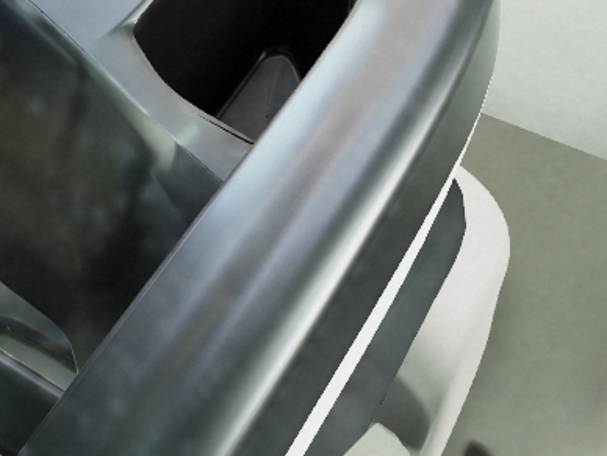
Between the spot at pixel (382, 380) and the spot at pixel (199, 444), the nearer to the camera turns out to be the spot at pixel (199, 444).
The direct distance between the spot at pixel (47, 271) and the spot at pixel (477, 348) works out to 105.4 cm.
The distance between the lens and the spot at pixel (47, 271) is 50.4 cm.
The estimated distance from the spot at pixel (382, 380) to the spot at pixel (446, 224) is 28.8 cm.
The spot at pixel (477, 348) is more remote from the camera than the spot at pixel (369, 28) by 97.0 cm.
